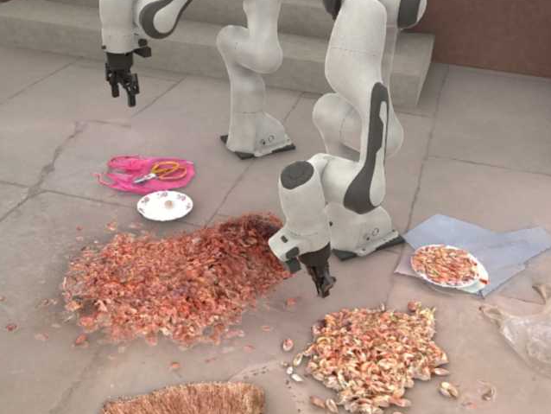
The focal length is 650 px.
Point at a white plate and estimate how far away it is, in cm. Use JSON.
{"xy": [155, 210], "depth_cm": 184.7}
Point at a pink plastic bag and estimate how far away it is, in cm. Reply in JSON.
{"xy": [144, 167], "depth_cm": 203.0}
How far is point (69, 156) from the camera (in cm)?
210.3
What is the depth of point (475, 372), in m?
1.380
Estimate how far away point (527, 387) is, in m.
1.349
